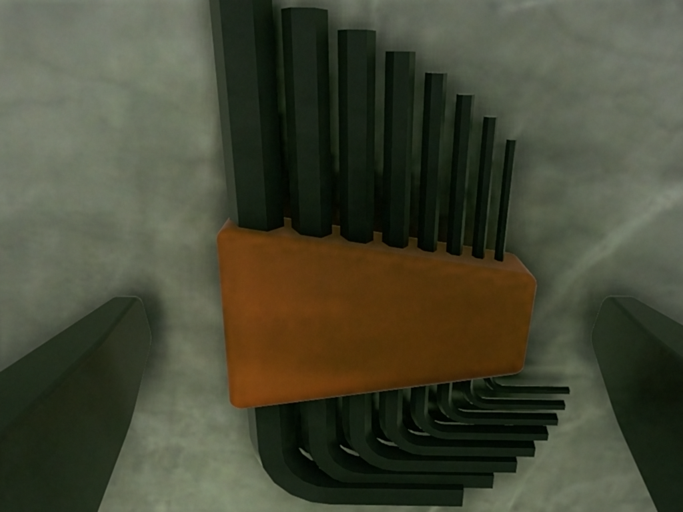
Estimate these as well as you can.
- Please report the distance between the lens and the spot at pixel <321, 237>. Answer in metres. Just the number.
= 0.080
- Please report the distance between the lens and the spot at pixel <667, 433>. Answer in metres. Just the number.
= 0.072
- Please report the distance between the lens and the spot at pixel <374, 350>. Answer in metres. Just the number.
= 0.083
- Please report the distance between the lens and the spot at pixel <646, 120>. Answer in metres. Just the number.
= 0.082
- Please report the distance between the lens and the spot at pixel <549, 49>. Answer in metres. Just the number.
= 0.078
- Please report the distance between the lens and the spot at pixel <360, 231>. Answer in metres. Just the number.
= 0.080
